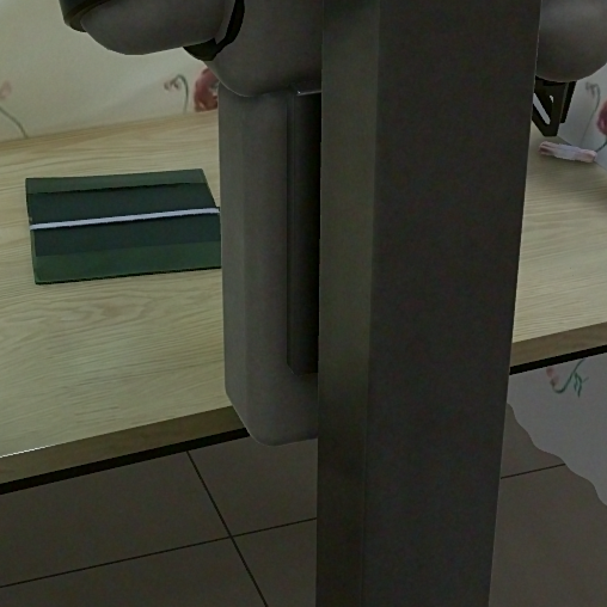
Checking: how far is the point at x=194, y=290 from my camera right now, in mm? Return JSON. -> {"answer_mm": 1433}
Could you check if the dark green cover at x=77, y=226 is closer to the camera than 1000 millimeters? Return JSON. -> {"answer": false}
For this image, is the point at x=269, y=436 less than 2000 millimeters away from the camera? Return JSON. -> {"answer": true}
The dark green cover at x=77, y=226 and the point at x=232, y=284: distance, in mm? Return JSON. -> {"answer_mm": 451}
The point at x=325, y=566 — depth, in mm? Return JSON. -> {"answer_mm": 1146}
